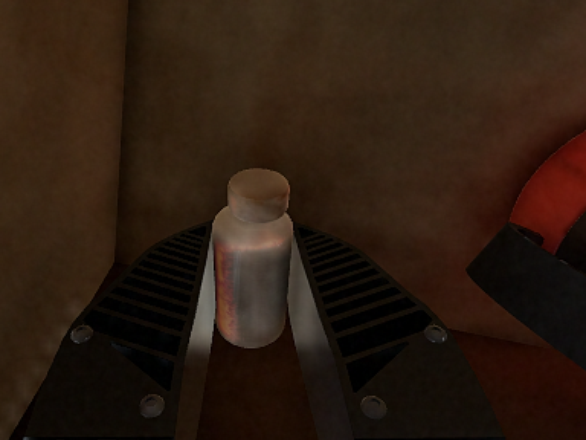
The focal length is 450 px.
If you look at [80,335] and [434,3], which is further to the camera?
[434,3]

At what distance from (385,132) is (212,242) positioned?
7.1 centimetres

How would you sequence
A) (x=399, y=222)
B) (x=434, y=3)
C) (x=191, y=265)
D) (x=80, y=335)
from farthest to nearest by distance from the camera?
(x=399, y=222) > (x=434, y=3) > (x=191, y=265) > (x=80, y=335)

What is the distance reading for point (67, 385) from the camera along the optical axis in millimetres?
71

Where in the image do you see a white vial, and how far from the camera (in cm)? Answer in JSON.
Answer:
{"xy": [252, 281], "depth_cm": 11.2}

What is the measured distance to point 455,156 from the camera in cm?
15.6

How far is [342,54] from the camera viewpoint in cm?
13.9

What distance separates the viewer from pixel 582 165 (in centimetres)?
14.3

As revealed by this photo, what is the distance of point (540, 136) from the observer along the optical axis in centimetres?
15.3

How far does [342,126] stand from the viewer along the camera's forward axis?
150 mm

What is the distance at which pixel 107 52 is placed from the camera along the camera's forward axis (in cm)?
12.1

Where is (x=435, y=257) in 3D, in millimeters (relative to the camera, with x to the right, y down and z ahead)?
(51, 13, 175)

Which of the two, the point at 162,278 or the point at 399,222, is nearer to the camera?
the point at 162,278

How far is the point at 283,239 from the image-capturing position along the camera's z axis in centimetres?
11.0

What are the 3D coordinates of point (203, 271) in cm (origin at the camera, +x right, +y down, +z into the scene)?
(-2.0, 1.1, 9.9)

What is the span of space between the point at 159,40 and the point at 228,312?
0.280 ft

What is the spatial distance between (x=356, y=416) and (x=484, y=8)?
0.118 m

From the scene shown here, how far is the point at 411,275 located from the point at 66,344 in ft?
0.432
